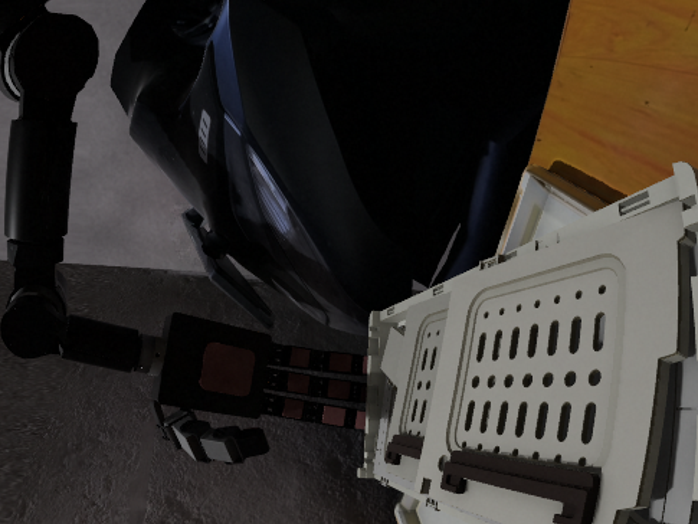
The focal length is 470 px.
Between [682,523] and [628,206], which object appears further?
[628,206]

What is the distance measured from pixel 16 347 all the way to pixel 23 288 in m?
0.07

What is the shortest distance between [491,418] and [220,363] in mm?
345

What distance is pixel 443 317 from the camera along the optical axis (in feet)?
1.41

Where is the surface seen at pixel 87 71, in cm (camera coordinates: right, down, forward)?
(-28.0, -21.4, 43.2)

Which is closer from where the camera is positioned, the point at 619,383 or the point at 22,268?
the point at 619,383

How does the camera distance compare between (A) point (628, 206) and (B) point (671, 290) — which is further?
(A) point (628, 206)

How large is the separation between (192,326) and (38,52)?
35.4 cm

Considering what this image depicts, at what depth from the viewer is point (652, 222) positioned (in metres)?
0.21

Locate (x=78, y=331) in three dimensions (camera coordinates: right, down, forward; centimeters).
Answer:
(-28.7, 6.6, 44.1)

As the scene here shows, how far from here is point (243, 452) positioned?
44.0 centimetres

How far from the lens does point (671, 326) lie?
185mm

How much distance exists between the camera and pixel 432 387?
16.12 inches

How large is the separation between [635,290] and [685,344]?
0.134 feet

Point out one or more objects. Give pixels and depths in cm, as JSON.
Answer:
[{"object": "perforated side panel", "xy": [661, 281], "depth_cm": 19.8}]

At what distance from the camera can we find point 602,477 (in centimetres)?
18.9

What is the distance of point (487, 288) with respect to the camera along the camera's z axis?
0.34 metres

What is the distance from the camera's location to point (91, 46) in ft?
1.40
